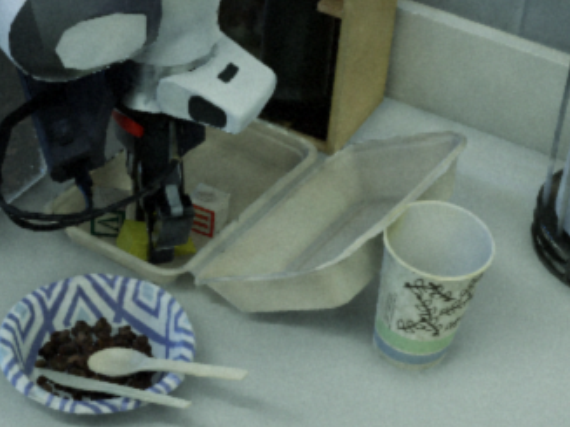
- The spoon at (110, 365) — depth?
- 4.1 feet
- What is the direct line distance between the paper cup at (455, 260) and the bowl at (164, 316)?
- 0.8 feet
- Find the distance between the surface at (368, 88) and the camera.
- 5.0 feet
